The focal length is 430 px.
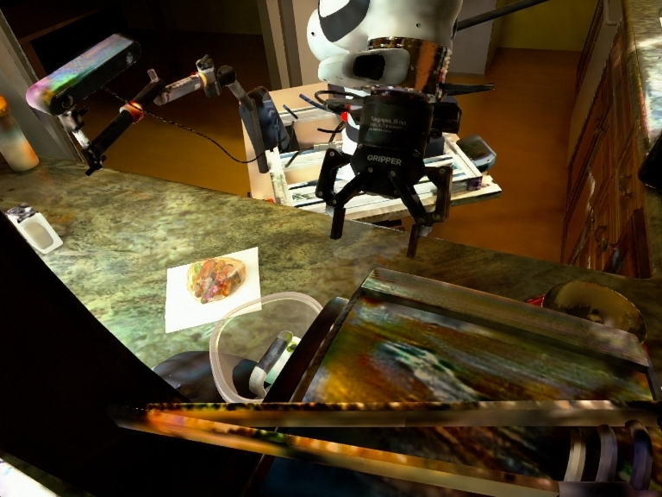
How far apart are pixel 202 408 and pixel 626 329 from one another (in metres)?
0.608

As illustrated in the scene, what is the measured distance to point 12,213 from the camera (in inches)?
31.52

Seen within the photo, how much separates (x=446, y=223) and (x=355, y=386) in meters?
2.087

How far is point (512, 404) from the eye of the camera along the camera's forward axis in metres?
0.176

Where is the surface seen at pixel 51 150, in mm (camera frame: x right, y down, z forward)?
(-819, -286, 1223)

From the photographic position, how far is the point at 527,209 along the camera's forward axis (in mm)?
2231

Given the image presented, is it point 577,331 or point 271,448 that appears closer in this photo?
point 271,448

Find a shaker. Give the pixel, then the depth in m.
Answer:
(42, 233), 0.825 m

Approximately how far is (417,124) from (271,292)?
1.327ft

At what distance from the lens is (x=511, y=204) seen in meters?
2.266

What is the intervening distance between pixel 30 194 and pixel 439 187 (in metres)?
1.017

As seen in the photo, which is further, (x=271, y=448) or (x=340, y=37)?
(x=340, y=37)

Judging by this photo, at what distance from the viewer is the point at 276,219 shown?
873mm

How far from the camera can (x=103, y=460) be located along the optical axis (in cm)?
22.4

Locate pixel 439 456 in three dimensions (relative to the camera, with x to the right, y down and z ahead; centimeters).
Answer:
(4.5, 8.7, 17.9)

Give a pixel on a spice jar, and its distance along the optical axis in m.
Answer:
(2, 135), 1.024 m

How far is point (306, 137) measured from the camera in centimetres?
131.9

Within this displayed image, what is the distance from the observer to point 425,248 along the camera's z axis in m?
0.780

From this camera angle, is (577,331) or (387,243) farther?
(387,243)
